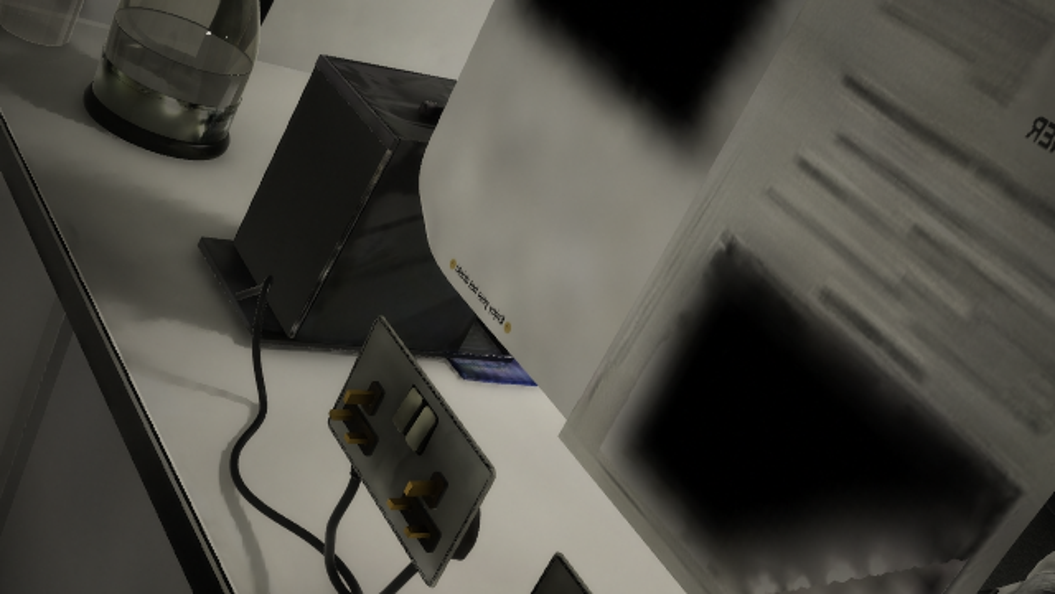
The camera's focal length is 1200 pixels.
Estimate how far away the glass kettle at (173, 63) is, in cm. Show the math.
True size: about 16.3 cm
Edges: (105, 41), (246, 87)
Size in pixels = sqrt((246 - 105)^2 + (87 - 41)^2) = 148 px
Distance from the camera = focal length * true size / size in pixels = 1200 * 16.3 / 148 = 132.2 cm
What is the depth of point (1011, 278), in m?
0.432
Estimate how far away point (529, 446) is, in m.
1.189
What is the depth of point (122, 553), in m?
0.992
